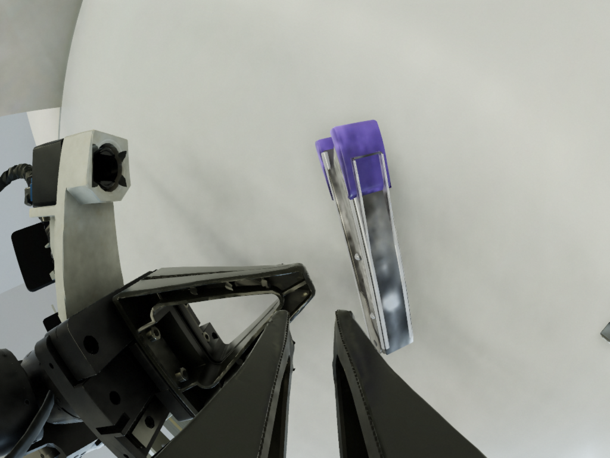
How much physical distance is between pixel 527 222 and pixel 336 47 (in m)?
0.132

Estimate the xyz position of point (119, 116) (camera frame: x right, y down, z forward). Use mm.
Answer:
(-206, -125, 245)

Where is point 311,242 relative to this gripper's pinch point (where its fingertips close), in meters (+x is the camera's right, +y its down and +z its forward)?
(0.002, -0.023, 0.081)

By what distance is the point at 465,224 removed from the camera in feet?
0.403

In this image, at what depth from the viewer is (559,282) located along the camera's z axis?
0.102 meters

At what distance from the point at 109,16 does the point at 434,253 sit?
432mm

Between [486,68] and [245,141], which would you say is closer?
[486,68]

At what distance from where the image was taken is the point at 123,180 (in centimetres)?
11.9

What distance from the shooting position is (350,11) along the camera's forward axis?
0.115 metres

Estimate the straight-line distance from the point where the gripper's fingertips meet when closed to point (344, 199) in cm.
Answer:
4.6

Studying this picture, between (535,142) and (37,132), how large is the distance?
42.04 inches

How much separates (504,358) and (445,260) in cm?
7.9

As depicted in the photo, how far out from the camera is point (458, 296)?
0.134m

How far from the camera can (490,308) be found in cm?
12.6

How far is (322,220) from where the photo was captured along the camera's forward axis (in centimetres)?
16.2

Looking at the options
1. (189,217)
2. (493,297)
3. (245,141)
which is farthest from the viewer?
(189,217)

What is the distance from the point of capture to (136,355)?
0.297 ft

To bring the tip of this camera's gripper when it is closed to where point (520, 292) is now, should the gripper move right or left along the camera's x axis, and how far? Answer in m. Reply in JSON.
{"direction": "right", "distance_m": 0.112}

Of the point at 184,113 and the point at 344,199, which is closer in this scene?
the point at 344,199

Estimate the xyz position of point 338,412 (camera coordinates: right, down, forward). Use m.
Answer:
(0.010, 0.054, 0.070)

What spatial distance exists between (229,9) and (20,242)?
68.28 inches

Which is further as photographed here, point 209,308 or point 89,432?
point 209,308

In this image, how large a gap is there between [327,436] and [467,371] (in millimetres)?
171

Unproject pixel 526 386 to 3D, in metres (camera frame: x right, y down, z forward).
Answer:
(0.146, 0.104, 0.121)

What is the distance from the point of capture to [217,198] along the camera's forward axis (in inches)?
7.83

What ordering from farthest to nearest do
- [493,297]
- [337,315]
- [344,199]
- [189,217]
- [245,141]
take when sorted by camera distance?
1. [189,217]
2. [245,141]
3. [493,297]
4. [344,199]
5. [337,315]

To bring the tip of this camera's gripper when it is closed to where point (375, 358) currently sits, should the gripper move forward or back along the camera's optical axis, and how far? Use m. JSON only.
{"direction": "back", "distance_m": 0.030}
